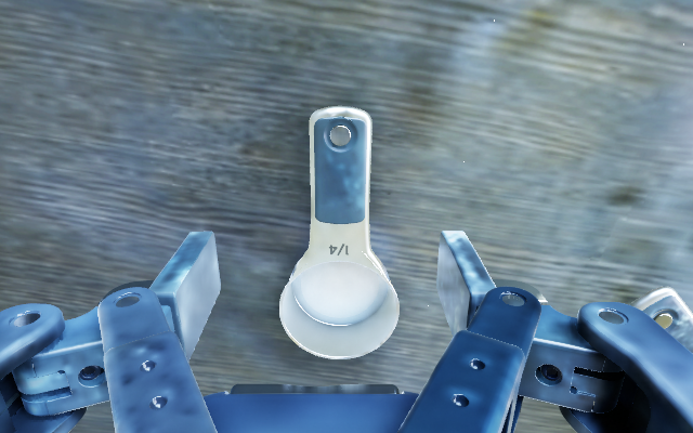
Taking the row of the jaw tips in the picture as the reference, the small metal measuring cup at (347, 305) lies below it.
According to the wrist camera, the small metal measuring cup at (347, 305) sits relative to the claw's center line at 7.4 cm down.
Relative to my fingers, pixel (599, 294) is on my right.
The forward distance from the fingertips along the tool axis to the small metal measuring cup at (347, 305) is 7.7 cm.
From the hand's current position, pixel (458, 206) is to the right.
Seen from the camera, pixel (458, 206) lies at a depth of 22.9 cm.
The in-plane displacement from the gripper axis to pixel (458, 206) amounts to 6.3 cm to the right and 1.5 cm down.
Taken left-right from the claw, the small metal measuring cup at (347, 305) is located 0.6 cm to the right.
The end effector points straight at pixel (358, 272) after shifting 1.3 cm to the right and 5.2 cm down.
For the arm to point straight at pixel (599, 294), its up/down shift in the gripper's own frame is 6.8 cm down.
